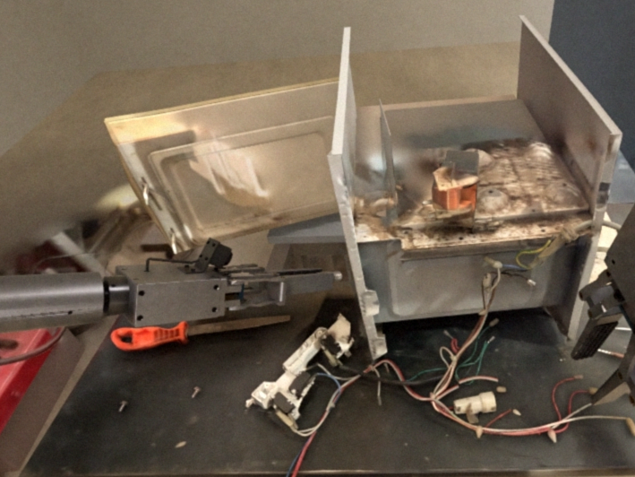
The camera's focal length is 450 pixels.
Depth of the electrical component at (450, 203) from the viewer? Use inches.
roughly 15.8 inches
Depth of the door switch assembly at (294, 385) from the viewer? Use inches.
roughly 22.7 inches
Depth of the white lamp socket at (467, 403) from the viewer? Use inches.
roughly 20.1 inches
Depth of the spot at (611, 75) from the viewer? Use inches.
roughly 63.3 inches
Depth of the spot at (155, 359) from the viewer? Use inches.
roughly 27.0 inches
Depth of the spot at (459, 405) from the viewer? Use inches.
roughly 20.2 inches
